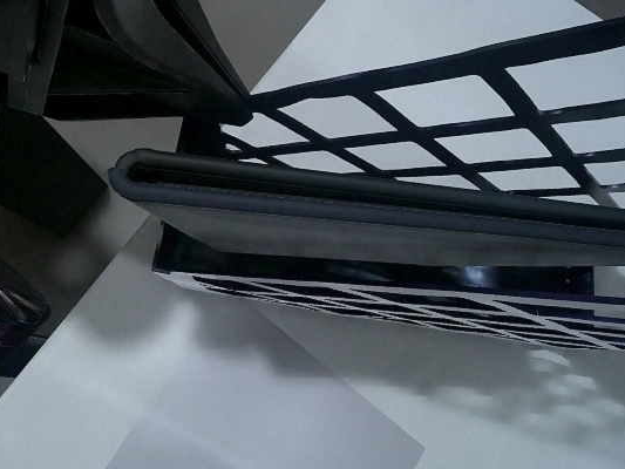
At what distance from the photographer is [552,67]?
36.9 centimetres

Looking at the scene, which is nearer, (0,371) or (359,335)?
(359,335)

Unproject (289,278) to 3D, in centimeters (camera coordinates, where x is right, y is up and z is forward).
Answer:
(-0.8, -1.4, 16.6)

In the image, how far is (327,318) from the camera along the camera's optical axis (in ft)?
1.034

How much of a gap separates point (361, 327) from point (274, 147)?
129 mm

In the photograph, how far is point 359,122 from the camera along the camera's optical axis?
1.128ft

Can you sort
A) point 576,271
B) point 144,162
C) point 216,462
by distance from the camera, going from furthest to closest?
point 576,271 → point 216,462 → point 144,162

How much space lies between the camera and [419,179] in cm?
34.0

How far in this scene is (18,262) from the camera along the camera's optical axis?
1.026m

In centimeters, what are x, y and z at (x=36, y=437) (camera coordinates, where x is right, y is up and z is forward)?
(-15.2, -11.3, 28.5)

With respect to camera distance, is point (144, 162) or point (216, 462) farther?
point (216, 462)

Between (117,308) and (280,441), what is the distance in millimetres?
123

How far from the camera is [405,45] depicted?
359mm

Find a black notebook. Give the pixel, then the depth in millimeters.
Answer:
(298, 211), 103 millimeters

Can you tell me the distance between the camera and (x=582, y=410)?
1.051 ft

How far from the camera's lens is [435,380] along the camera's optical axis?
31.5 centimetres

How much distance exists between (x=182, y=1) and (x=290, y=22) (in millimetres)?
1122

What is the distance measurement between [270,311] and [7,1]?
9.21 inches
